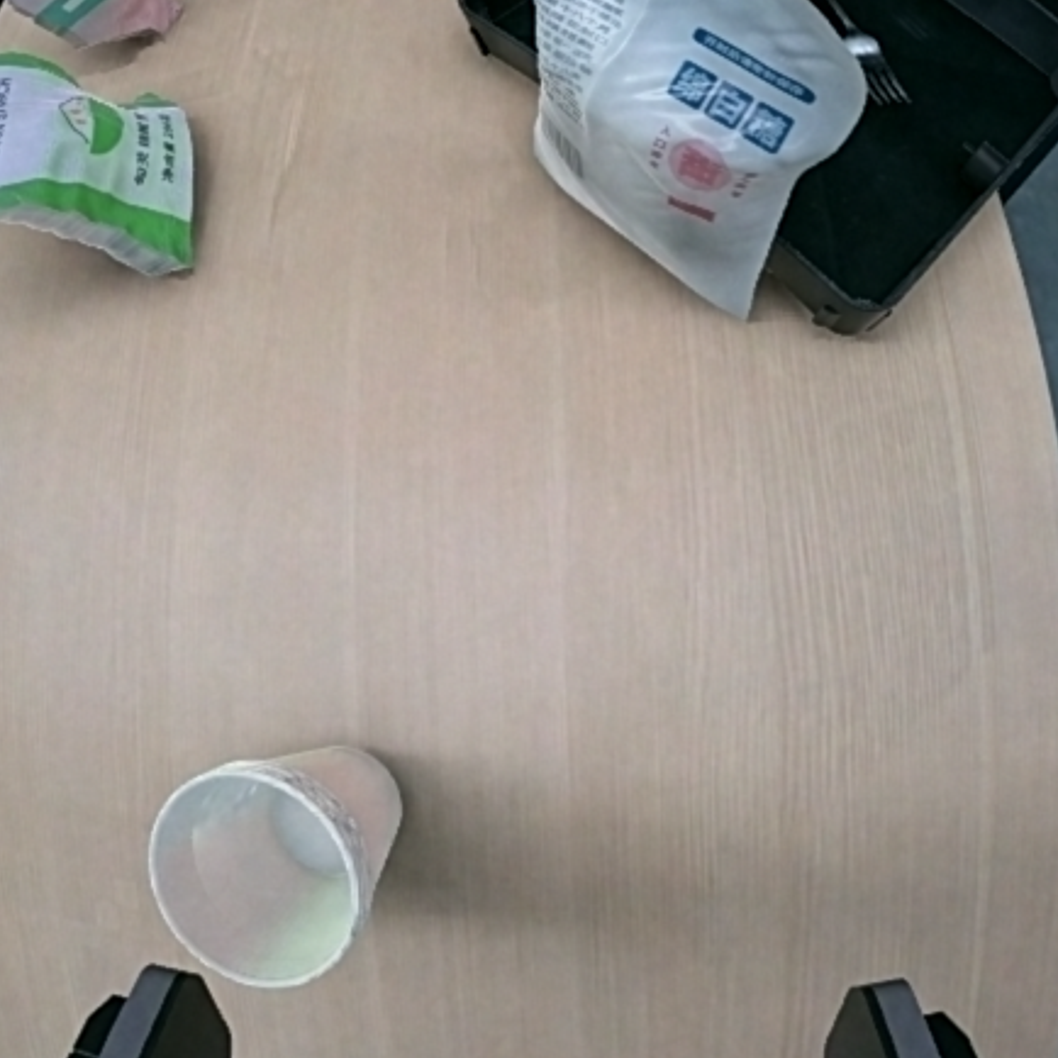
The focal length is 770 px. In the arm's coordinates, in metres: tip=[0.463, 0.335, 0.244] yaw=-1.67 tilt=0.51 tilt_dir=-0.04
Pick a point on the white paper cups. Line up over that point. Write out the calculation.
White paper cups: at (259, 898)
Where the gripper would land: (565, 760)
Offset right in the image ≈ -0.114 m
Offset up in the image ≈ -0.053 m
Image right, in the arm's axes = (cos(yaw), sin(yaw)) = (cos(-1.67), sin(-1.67)) = (-0.099, -0.995)
Image up, in the arm's axes = (-sin(yaw), cos(yaw)) = (0.995, -0.099)
Move = offset right * image right + offset up * image up = -0.114 * (-0.099, -0.995) + (-0.053) * (0.995, -0.099) = (-0.041, 0.119) m
New position = tip + move = (0.463, 0.335) + (-0.041, 0.119) = (0.422, 0.454) m
Length of the move = sqrt((-0.041)^2 + 0.119^2) = 0.126 m
Lined up before moving (within 0.02 m)? 0.126 >= 0.02, so no
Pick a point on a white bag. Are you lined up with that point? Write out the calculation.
White bag: at (649, 42)
Where the gripper would land: (565, 760)
Offset right in the image ≈ 0.032 m
Offset up in the image ≈ 0.247 m
Image right, in the arm's axes = (cos(yaw), sin(yaw)) = (cos(-1.67), sin(-1.67)) = (-0.099, -0.995)
Image up, in the arm's axes = (-sin(yaw), cos(yaw)) = (0.995, -0.099)
Move = offset right * image right + offset up * image up = 0.032 * (-0.099, -0.995) + 0.247 * (0.995, -0.099) = (0.243, -0.056) m
New position = tip + move = (0.463, 0.335) + (0.243, -0.056) = (0.706, 0.279) m
Length of the move = sqrt(0.243^2 + (-0.056)^2) = 0.249 m
Lined up (within 0.02 m)? 0.249 >= 0.02, so no
